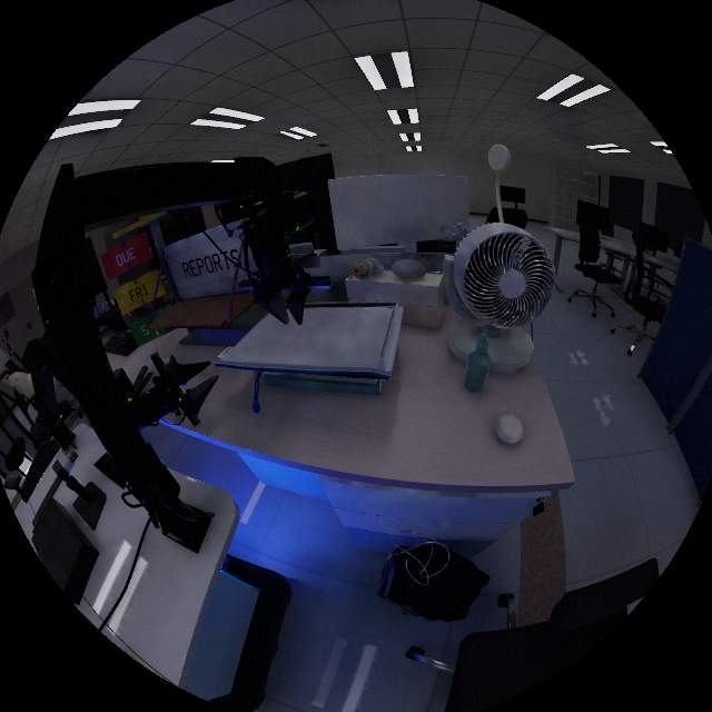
Question: Give the depth of the fan located at 503,282 relative to the camera. Give it in cm. Answer in JSON.
Answer: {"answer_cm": 38.2}

Question: I want to know how far the brown board located at 193,308 is from the camera. Give it in cm. Answer in JSON.
Answer: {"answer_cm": 64.1}

Question: Camera-to-green bottle located at 475,358 range, in cm? Answer in JSON.
Answer: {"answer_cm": 41.5}

